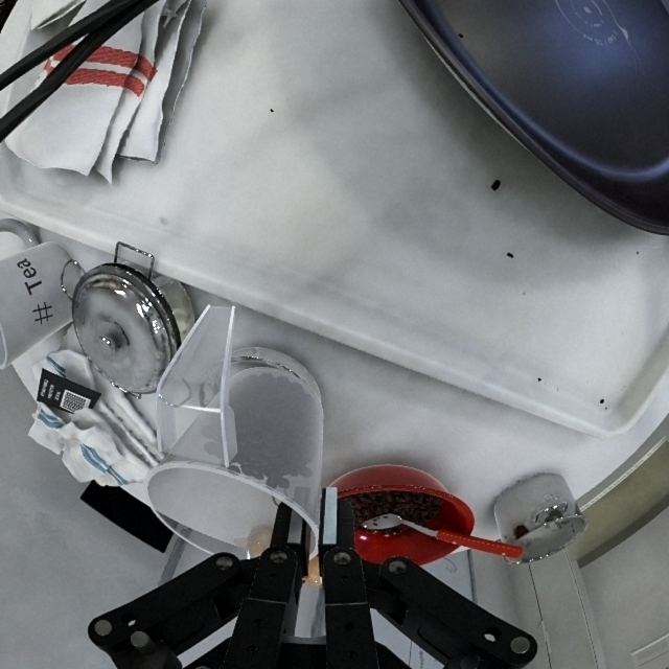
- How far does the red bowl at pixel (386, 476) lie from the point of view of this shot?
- 24.4 centimeters
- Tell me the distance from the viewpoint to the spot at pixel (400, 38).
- 13.2 centimeters
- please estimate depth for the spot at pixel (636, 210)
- 12.4 centimeters
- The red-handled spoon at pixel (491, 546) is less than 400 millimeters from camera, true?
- yes
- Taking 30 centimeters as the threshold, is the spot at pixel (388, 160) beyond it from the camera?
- no
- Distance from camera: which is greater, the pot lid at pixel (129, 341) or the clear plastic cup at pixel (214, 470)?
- the pot lid
